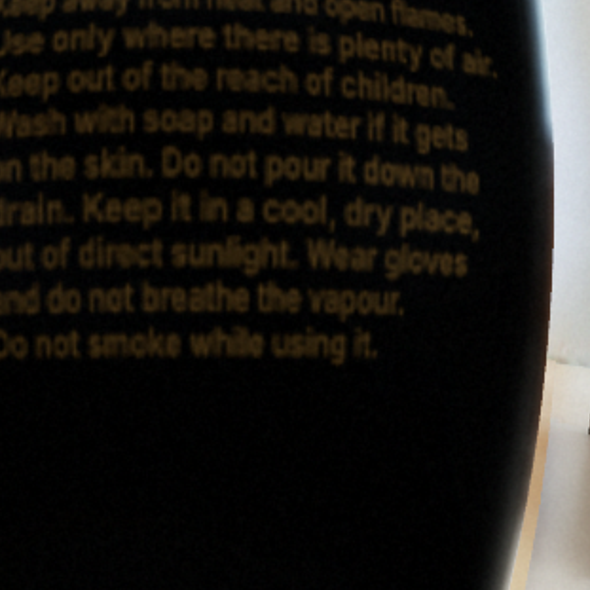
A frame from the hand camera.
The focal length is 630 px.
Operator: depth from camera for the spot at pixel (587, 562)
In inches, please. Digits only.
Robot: 11.2
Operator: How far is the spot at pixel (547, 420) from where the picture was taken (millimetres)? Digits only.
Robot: 569
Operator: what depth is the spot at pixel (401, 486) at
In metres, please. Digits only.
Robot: 0.069
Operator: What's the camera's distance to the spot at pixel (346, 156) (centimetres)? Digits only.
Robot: 6.6
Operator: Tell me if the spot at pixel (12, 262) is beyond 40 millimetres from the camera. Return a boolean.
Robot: True
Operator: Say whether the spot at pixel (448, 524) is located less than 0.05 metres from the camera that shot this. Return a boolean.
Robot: False
